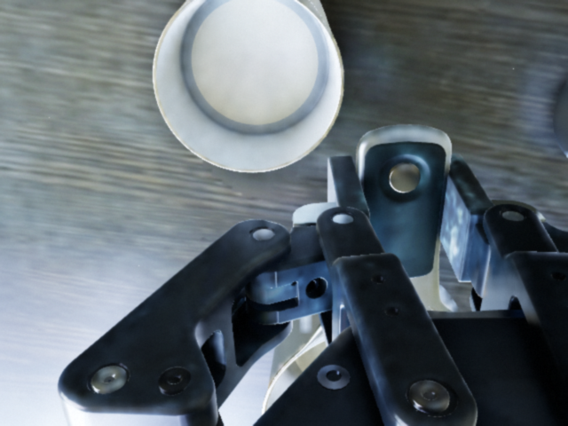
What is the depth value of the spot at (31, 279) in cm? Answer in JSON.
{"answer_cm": 29.8}

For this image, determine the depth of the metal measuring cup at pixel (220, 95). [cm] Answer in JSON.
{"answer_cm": 24.6}

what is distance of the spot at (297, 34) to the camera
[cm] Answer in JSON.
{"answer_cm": 23.3}

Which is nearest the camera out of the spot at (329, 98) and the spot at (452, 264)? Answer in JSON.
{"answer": "spot at (452, 264)"}

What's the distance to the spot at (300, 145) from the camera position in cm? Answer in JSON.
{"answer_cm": 23.0}

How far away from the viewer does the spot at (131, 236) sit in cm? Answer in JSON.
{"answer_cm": 28.4}

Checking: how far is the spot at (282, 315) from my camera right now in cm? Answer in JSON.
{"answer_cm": 12.6}

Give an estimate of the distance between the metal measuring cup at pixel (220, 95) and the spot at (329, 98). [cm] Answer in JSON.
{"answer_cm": 5.0}

